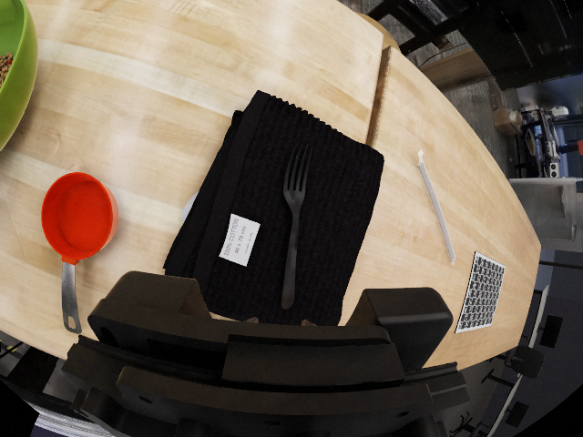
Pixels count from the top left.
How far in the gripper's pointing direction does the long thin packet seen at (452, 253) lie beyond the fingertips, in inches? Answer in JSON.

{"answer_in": 9.3}

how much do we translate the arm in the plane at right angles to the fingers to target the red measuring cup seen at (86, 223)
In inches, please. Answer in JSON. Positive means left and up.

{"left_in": 7.4, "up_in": 1.7}

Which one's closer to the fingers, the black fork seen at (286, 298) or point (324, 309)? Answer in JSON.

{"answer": "black fork seen at (286, 298)"}

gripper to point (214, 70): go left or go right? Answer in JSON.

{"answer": "left"}

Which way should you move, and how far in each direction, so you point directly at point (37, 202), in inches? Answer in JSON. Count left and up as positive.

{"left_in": 9.7, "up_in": 2.8}

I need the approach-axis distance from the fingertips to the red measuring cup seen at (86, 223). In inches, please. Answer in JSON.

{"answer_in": 2.2}

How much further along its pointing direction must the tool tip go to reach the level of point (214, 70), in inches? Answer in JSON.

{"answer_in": 6.9}

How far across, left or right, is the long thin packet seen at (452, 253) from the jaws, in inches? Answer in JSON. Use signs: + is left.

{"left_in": -12.3}

